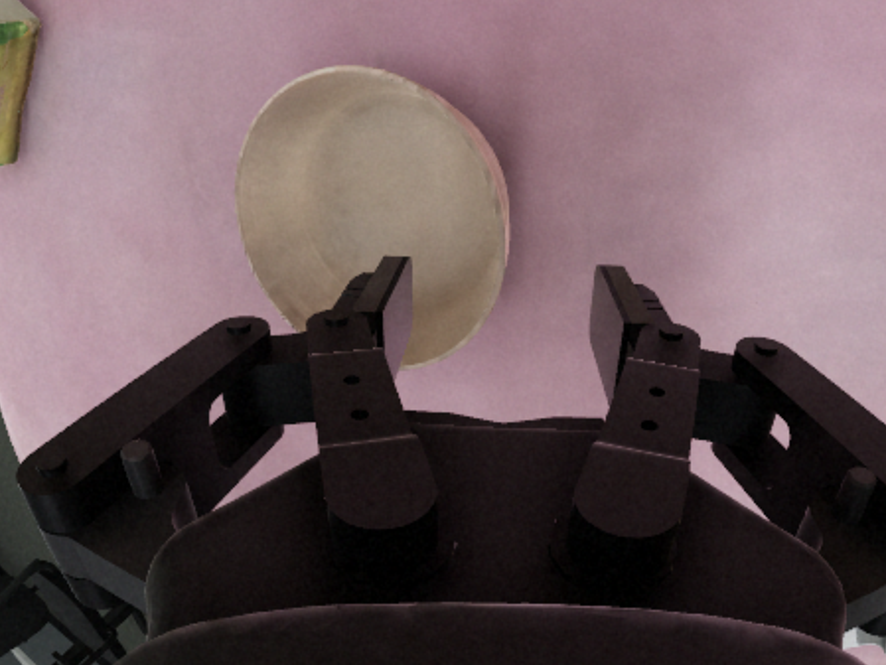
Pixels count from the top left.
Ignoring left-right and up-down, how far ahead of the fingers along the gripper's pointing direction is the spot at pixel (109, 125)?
~18.3 centimetres
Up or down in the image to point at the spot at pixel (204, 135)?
up
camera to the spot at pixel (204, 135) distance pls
~29.6 centimetres
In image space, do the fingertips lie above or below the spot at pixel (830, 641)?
above
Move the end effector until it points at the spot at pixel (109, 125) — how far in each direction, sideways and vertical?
left by 24.8 centimetres / up by 3.1 centimetres
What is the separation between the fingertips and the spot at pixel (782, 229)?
~12.8 centimetres
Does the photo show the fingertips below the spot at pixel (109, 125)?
yes
